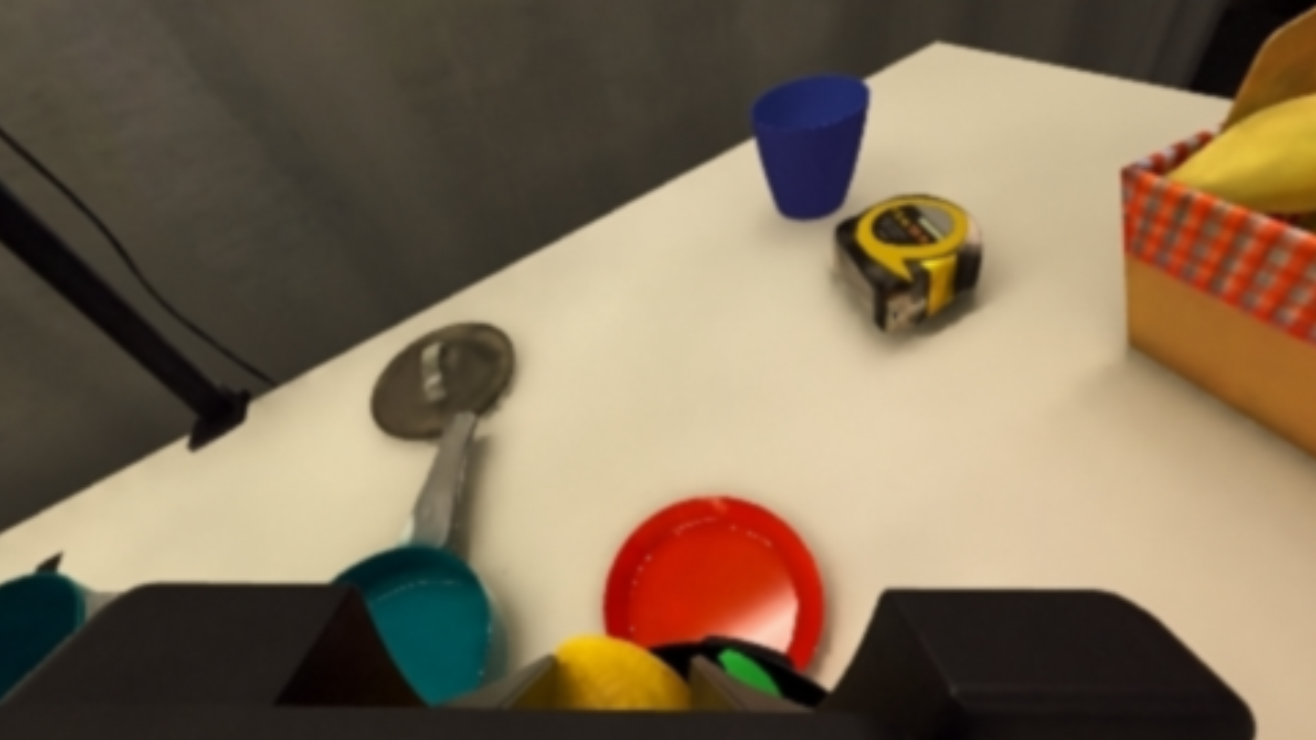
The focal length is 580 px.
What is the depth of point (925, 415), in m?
0.304
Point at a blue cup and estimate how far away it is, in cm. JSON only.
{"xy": [815, 171], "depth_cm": 39.6}
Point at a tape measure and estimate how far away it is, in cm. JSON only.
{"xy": [908, 234], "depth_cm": 33.2}
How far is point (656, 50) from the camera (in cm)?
75.8
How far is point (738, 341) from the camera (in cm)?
37.4
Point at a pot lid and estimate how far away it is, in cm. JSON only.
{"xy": [415, 393], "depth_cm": 40.8}
